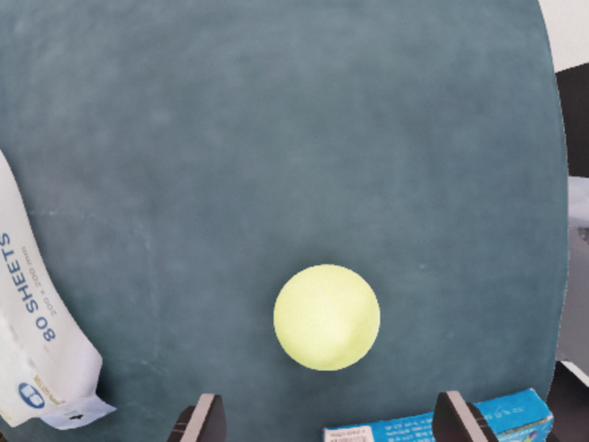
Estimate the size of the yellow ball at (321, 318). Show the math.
Physical span: about 6.3 cm
Endpoints: (273, 318), (379, 318)
Span in pixels = 379 - 273 = 106 px
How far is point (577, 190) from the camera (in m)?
0.597
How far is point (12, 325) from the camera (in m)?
0.179
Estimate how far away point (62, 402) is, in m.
0.196
